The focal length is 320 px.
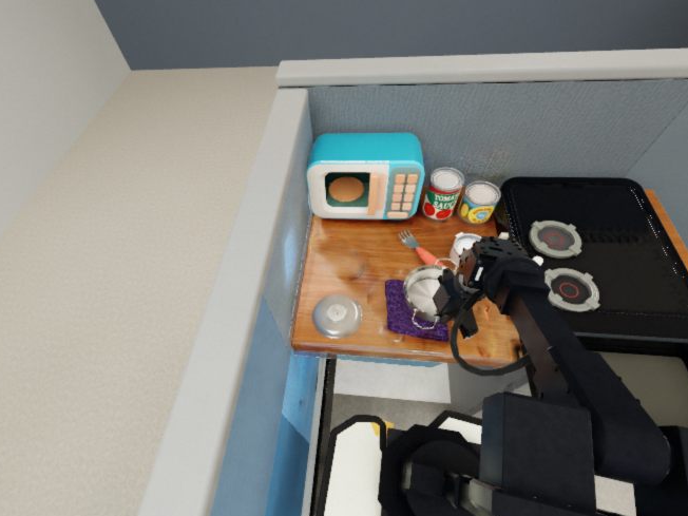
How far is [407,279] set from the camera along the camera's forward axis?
54.9cm

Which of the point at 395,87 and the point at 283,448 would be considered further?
the point at 395,87

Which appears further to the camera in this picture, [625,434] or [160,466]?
[160,466]

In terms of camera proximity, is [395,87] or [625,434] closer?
[625,434]

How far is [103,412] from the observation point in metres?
1.14

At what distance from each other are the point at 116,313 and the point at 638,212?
6.033 ft

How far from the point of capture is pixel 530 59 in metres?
0.63

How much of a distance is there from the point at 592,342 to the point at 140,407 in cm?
144.1

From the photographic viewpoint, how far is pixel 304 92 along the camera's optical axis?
0.63 meters

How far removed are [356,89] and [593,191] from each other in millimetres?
515

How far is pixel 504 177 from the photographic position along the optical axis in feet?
2.54

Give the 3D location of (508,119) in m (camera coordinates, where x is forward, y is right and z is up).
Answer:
(0.675, 0.302, 0.246)

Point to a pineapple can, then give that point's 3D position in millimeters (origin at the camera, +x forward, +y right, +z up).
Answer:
[475, 203], at (679, 253, 95)

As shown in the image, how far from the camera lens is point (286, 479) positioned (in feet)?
1.78

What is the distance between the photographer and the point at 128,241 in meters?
1.70

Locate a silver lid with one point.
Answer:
(327, 318)

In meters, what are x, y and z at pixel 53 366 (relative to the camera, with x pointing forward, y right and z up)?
(1.256, -1.282, -0.487)

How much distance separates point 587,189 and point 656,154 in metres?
0.14

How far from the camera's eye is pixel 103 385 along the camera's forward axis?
47.40 inches

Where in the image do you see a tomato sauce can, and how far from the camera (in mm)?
(443, 191), 666 mm
